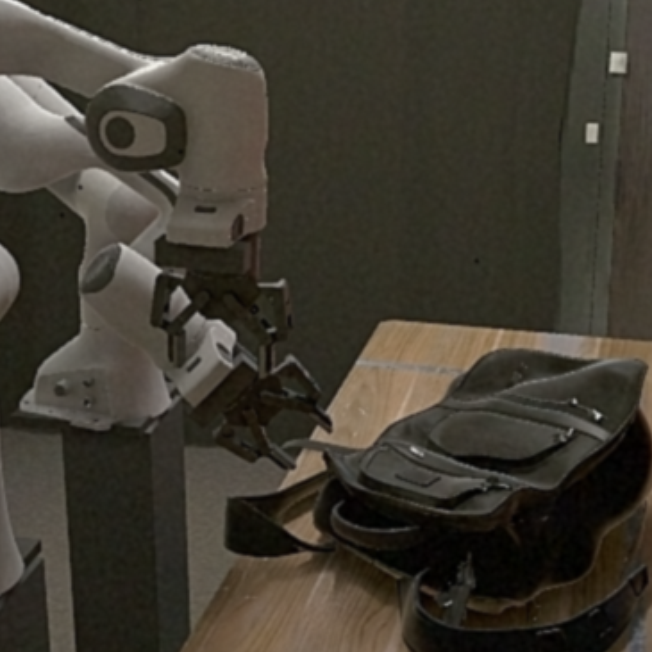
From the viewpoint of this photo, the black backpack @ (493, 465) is 5.2 feet away.
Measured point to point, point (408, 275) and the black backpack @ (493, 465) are 6.4 feet apart.
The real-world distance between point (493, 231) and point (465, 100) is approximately 1.2 feet.
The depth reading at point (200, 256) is 4.1 feet.
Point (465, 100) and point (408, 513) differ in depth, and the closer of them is point (408, 513).
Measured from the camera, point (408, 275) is 11.6 feet away.
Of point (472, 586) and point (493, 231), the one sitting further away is point (493, 231).
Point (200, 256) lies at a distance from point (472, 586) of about 1.5 feet.
